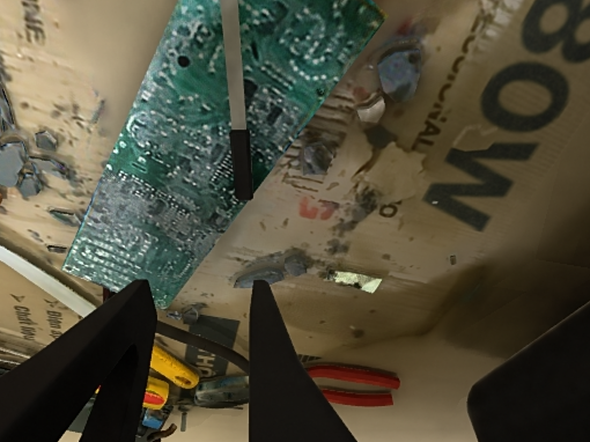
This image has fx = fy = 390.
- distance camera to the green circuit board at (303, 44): 16.1 centimeters
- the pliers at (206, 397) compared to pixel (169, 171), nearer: pixel (169, 171)
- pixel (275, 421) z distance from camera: 4.6 centimeters
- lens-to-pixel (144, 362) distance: 8.6 centimeters
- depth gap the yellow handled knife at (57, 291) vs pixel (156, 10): 10.2 centimeters
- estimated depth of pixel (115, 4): 17.5 centimeters
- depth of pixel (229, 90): 16.8 centimeters
